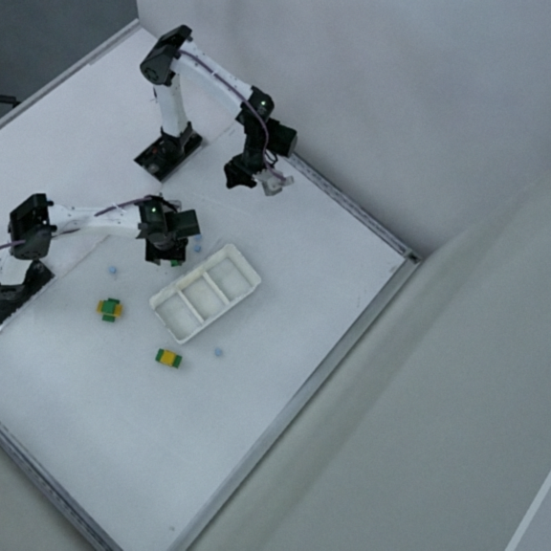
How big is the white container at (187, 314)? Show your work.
True size ≈ 29.1 cm
Edges: (163, 323), (246, 260)
Size in the image = sqrt((246 - 163)^2 + (323 - 260)^2) = 104 px
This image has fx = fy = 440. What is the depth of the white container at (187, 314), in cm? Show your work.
Depth = focal length * true size / size in the image = 440 * 29.1 / 104 = 123.1 cm
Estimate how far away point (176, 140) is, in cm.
123.4
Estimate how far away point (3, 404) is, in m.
1.14
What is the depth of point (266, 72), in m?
1.28
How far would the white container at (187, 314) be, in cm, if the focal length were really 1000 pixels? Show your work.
Depth = focal length * true size / size in the image = 1000 * 29.1 / 104 = 279.8 cm
